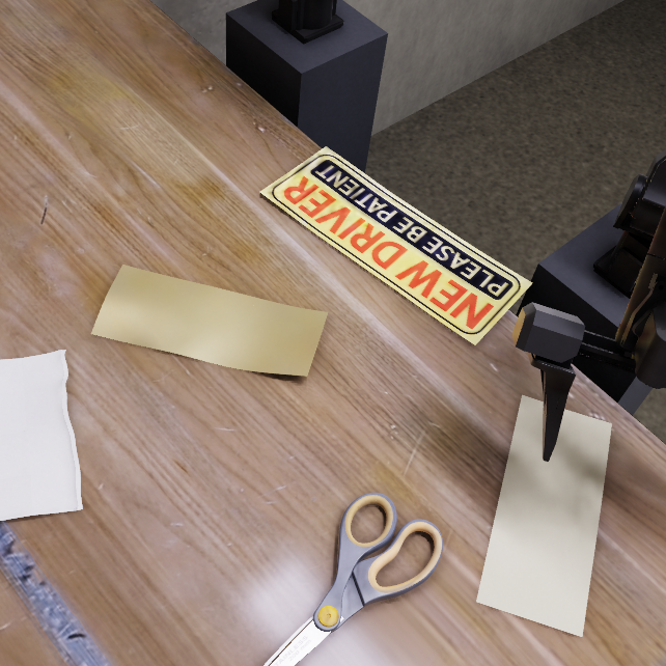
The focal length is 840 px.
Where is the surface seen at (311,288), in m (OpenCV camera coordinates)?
(-0.020, -0.041, 0.784)

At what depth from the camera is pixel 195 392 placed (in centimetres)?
70.5

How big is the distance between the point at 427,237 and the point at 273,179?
0.17 m

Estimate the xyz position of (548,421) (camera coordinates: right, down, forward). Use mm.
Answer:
(148, 61, 574)

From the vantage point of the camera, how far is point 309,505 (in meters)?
0.65

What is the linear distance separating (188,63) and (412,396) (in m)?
0.49

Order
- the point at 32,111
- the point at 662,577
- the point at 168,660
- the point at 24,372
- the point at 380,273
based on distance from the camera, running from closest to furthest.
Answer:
the point at 168,660 < the point at 662,577 < the point at 24,372 < the point at 380,273 < the point at 32,111

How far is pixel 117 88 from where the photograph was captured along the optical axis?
0.93 m

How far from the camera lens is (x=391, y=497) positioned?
66.4cm

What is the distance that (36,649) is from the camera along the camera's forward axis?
1.879 ft

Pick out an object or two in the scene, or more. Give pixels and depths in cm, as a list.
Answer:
- yellow new driver sticker [442, 258]: 82.1 cm
- gold rectangular sheet [273, 345]: 73.6 cm
- grey scissors [348, 595]: 60.7 cm

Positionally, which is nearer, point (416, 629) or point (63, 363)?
point (416, 629)

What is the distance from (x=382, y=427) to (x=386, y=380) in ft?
0.16

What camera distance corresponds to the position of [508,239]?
2.06 metres

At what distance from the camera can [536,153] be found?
2268mm

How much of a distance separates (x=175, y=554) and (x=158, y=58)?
588 mm

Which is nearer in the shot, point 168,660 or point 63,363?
point 168,660

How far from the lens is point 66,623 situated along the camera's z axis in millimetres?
585
